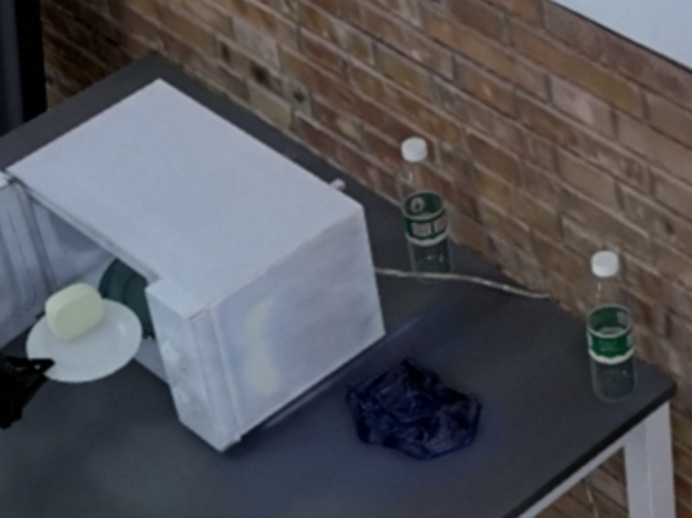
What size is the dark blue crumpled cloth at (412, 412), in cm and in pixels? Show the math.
Real span ≈ 15.5 cm
Edges: (359, 439), (458, 390)
Span in pixels = √((458 - 359)² + (439 - 390)²) = 110 px
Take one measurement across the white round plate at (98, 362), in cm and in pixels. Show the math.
Real span ≈ 14.6 cm
Edges: (36, 358), (140, 326)
Span in pixels = √((140 - 36)² + (358 - 326)²) = 109 px
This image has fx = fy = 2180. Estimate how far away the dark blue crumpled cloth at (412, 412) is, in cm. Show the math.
Depth = focal length × real span / span in pixels = 2180 × 15.5 / 110 = 307.2 cm
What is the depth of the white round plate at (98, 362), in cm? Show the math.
Depth = focal length × real span / span in pixels = 2180 × 14.6 / 109 = 292.0 cm
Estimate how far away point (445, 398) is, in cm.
298.1
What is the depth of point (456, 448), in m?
2.948
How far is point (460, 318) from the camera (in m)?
3.140
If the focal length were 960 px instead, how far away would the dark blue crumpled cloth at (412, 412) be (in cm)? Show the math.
Depth = focal length × real span / span in pixels = 960 × 15.5 / 110 = 135.3 cm
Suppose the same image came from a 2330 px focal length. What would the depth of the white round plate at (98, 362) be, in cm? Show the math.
Depth = focal length × real span / span in pixels = 2330 × 14.6 / 109 = 312.1 cm
